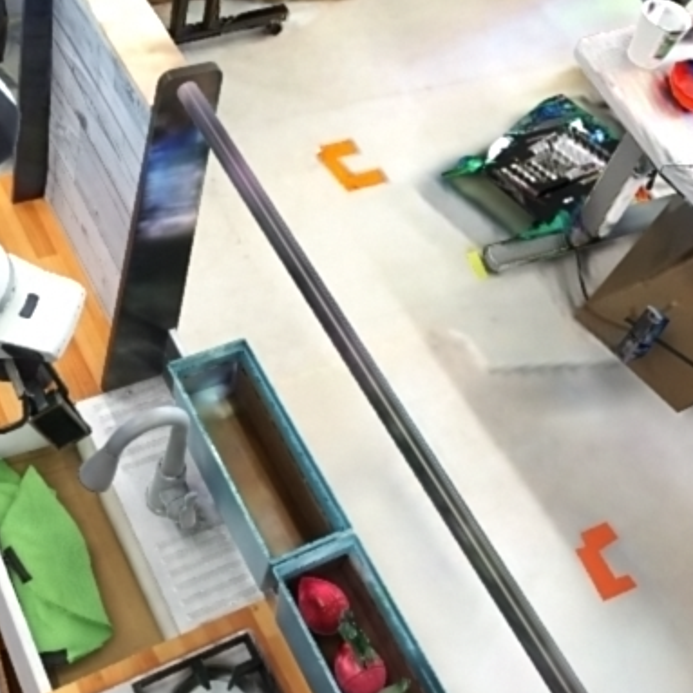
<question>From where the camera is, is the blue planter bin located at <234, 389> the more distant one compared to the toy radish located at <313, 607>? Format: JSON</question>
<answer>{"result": true}</answer>
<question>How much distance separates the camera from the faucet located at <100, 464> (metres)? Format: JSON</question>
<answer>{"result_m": 1.13}</answer>
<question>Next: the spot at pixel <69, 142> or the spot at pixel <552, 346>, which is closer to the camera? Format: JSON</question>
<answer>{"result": "spot at pixel <69, 142>"}</answer>
